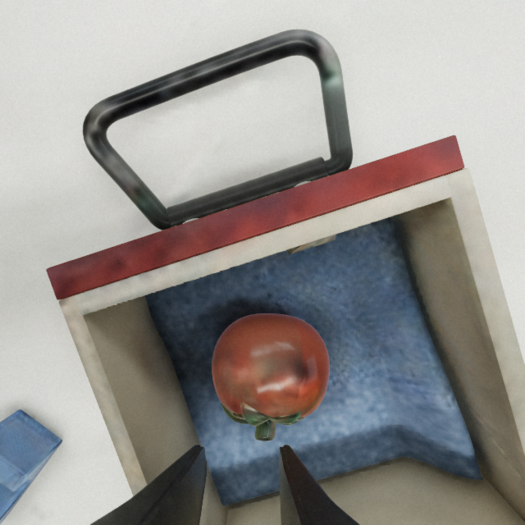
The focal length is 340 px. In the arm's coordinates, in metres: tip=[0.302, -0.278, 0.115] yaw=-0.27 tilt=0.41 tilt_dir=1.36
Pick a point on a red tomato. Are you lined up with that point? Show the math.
Red tomato: pixel (266, 370)
Where the gripper would land: (246, 423)
Offset right in the image ≈ 0.007 m
Offset up in the image ≈ 0.023 m
Image right, in the arm's axes = (cos(yaw), sin(yaw)) = (cos(-0.27), sin(-0.27)) = (0.964, -0.267)
Image up, in the arm's axes = (-sin(yaw), cos(yaw)) = (0.267, 0.964)
Move = offset right · image right + offset up · image up = 0.007 · (0.964, -0.267) + 0.023 · (0.267, 0.964) = (0.013, 0.020) m
Target = tip + move = (0.302, -0.278) + (0.013, 0.020) = (0.315, -0.258) m
Length of the move = √(0.013² + 0.020²) = 0.024 m
Lined up (within 0.02 m)? 0.024 ≥ 0.02, so no
